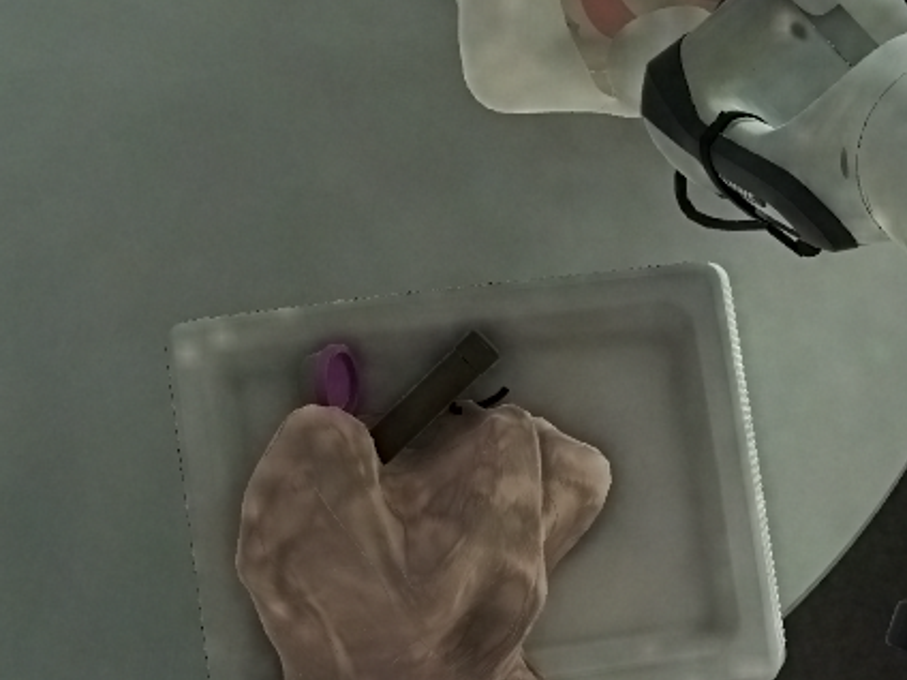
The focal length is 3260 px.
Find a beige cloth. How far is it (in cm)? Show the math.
Location: (339, 569)
Edge pixels: (237, 552), (566, 552)
Size in the image = 566 - 237 = 329 px
Actual size ~ 20.5 cm
Distance = focal length * actual size / size in the image = 3260 * 20.5 / 329 = 203.1 cm
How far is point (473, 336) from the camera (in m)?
1.977
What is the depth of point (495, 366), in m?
2.001
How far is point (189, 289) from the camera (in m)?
2.159
